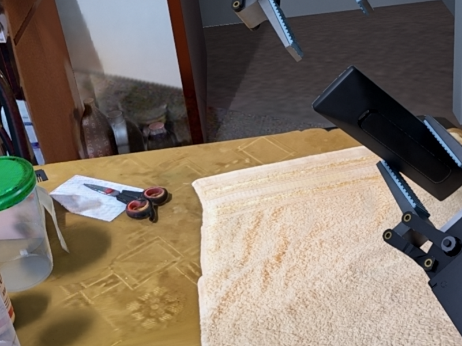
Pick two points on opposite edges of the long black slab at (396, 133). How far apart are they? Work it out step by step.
True size ≈ 4.4 cm
Opposite edges: (378, 156), (413, 114)
Size in the image = √((413 - 378)² + (156 - 114)²) = 55 px
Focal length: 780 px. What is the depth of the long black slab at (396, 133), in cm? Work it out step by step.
Depth = focal length × true size / size in the image = 780 × 4.4 / 55 = 62.4 cm
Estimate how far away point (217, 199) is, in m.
1.014
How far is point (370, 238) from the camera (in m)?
0.915
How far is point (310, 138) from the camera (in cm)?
113.5
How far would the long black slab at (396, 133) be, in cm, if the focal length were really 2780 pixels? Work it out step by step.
Depth = focal length × true size / size in the image = 2780 × 4.4 / 55 = 222.4 cm
